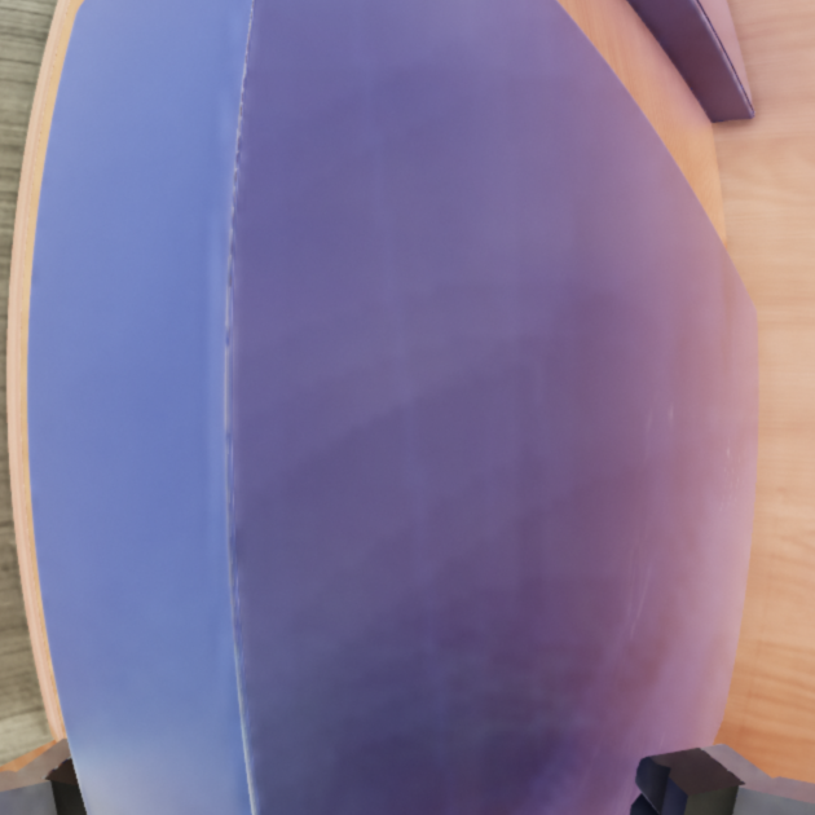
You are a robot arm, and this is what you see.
Q: What is the fingertip distance to the spot at 754,709?
A: 152 mm B: 440 mm C: 259 mm
A: B: 440 mm
